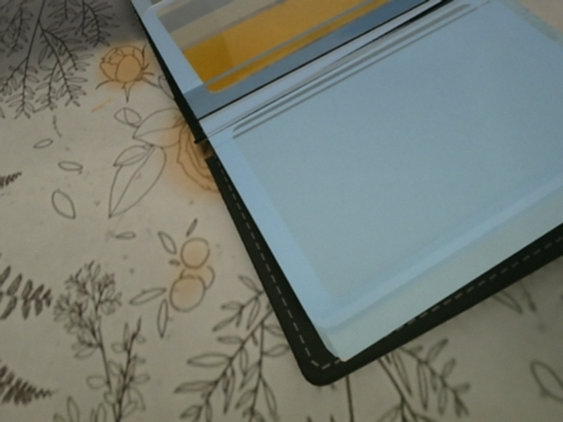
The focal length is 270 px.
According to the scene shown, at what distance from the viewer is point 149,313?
0.071m

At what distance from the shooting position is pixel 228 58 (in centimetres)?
7.7

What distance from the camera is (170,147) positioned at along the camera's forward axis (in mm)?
88

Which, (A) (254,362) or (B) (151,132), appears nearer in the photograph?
(A) (254,362)

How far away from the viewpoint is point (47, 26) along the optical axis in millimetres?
113

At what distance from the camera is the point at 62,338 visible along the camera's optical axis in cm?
7.1

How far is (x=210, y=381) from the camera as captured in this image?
65mm

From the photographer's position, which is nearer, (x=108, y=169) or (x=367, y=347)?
(x=367, y=347)

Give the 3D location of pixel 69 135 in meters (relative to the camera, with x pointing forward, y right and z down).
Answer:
(0.093, -0.072, -0.026)

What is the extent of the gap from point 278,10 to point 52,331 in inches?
4.36

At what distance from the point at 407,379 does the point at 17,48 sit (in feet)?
0.580

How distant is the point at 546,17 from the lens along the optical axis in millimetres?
92

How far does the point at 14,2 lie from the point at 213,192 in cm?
13.6

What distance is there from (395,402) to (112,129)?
0.369ft

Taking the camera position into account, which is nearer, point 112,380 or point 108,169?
point 112,380

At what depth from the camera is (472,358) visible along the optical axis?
62 mm

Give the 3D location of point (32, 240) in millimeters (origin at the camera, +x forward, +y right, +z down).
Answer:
(82, -74, 9)

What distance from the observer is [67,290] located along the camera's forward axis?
0.248 ft

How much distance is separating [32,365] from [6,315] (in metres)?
0.017

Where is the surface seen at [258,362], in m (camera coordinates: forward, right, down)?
(0.065, -0.006, 0.036)

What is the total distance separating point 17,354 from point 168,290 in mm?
42
